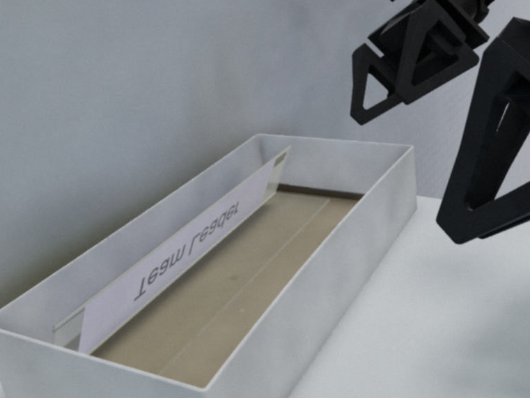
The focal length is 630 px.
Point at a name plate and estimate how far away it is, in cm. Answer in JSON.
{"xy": [138, 311], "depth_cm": 40.8}
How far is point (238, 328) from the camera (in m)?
0.384
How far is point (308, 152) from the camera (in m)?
0.533
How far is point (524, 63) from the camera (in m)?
0.233
